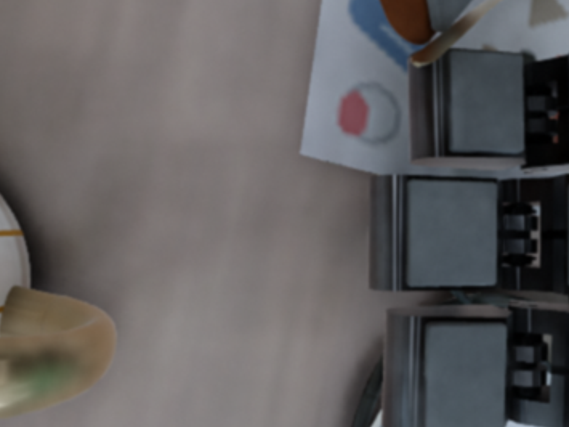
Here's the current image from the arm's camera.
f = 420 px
Question: What's the camera depth reading for the spot at (x=500, y=422) (centimetres)? Answer in JSON.
Answer: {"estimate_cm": 8.8}

Question: what depth is the spot at (x=422, y=252) at
Give it in centimetres. Answer in JSON.
Answer: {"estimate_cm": 9.6}

Question: Is the spot at (x=395, y=180) in excess of 4 cm from the lens? Answer in JSON.
Answer: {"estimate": true}

Question: Less than 20 cm between the lens and the spot at (x=537, y=288)? Answer in JSON.
Answer: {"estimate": true}

